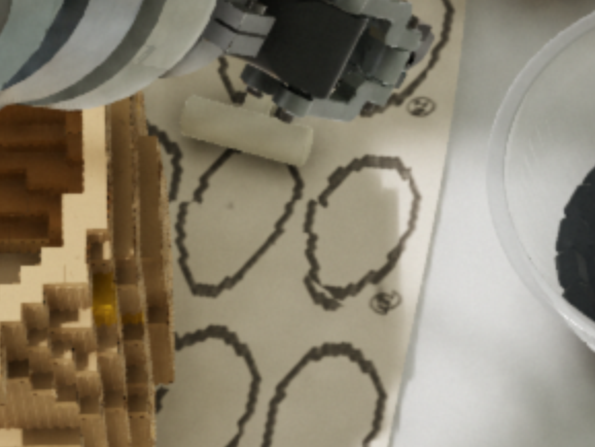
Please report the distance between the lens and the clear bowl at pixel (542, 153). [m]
1.39m
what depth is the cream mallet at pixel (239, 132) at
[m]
1.42m
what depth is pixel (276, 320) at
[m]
1.40m
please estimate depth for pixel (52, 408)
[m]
1.28m
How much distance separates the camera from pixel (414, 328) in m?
1.40m
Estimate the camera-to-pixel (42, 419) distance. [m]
1.28m
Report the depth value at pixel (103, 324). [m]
1.28m
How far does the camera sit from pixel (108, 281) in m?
1.28m
